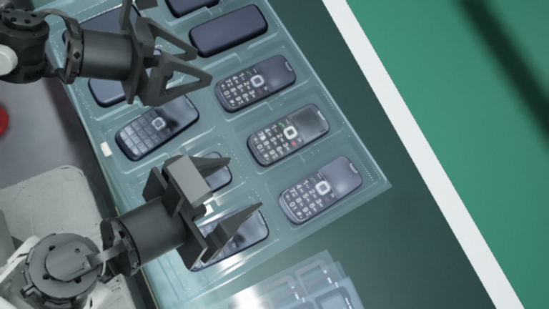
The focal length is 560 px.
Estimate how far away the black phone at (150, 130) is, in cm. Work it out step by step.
True size ≈ 12.2 cm
Endpoints: (121, 150), (192, 103)
Apparent size = √((192 − 121)² + (150 − 103)²) = 85 px
Distance = focal length × true size / apparent size = 560 × 12.2 / 85 = 80.4 cm
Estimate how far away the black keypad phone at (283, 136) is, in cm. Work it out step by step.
True size ≈ 12.1 cm
Endpoints: (251, 155), (323, 115)
Apparent size = √((323 − 251)² + (155 − 115)²) = 82 px
Distance = focal length × true size / apparent size = 560 × 12.1 / 82 = 82.6 cm
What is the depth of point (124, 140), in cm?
78.2
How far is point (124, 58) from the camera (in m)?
0.650
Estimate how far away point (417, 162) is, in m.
0.820
